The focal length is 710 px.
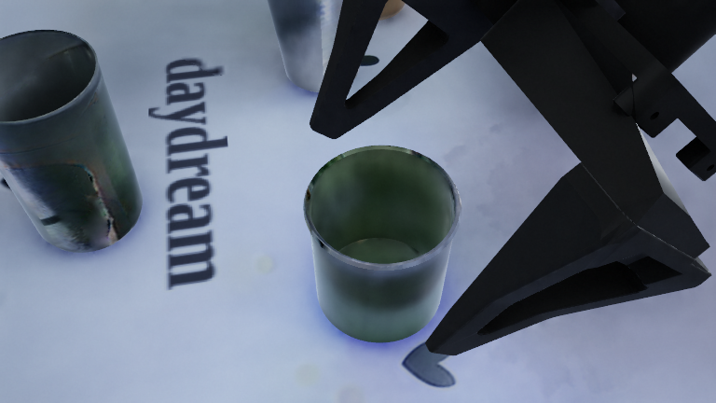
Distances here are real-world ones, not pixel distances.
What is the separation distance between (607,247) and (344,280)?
18.9 cm

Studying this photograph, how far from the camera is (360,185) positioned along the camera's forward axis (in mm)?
382

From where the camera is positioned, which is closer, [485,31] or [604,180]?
[604,180]

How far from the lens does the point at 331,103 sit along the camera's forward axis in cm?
26.8

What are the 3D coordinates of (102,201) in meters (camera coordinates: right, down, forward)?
(-0.141, 0.000, 0.393)

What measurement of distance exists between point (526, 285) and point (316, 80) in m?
0.335

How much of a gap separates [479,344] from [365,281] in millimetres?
116

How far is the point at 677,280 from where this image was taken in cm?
19.6

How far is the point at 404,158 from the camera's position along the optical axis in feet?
1.198

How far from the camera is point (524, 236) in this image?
180mm

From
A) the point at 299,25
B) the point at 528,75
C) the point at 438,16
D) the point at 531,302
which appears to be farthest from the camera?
the point at 299,25

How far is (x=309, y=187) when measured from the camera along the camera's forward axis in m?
0.346

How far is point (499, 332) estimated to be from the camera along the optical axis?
0.215 metres

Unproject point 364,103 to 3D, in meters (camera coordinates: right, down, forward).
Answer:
(0.003, -0.038, 0.276)

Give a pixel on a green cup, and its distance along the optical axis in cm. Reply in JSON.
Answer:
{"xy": [373, 284], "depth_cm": 33.2}

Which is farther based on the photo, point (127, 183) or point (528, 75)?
point (127, 183)

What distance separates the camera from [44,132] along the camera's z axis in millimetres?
340

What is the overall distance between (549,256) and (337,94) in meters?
0.120

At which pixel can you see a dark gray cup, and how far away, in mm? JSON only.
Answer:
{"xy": [55, 160], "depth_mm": 355}
